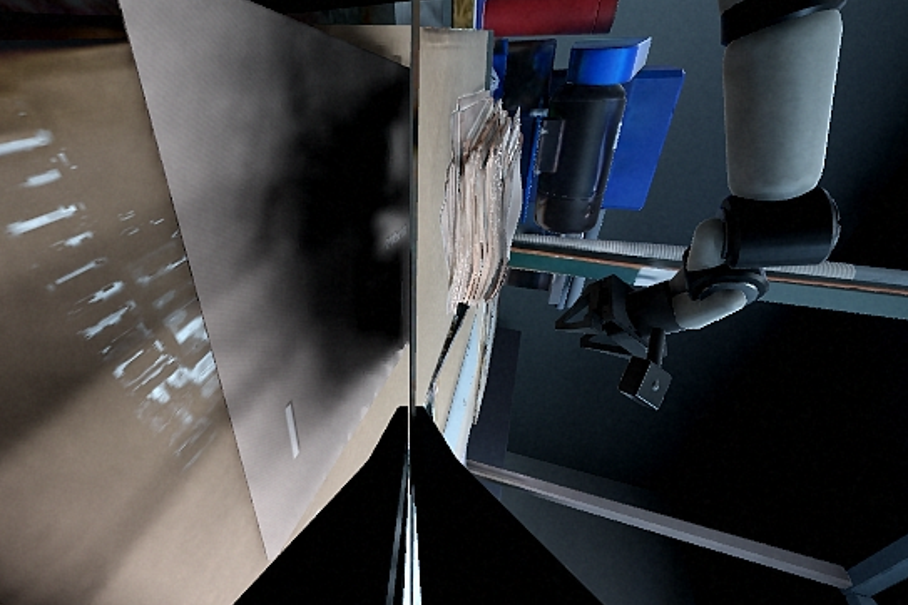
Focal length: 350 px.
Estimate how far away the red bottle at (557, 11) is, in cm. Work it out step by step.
Physical size ~ 22.0 cm
Endpoints: (483, 14), (617, 10)
Apparent size = sqrt((617 - 483)**2 + (14 - 10)**2) = 134 px
Depth = focal length * physical size / apparent size = 350 * 22.0 / 134 = 57.5 cm
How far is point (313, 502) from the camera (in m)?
0.189
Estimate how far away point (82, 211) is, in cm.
7.5
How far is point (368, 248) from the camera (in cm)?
20.8
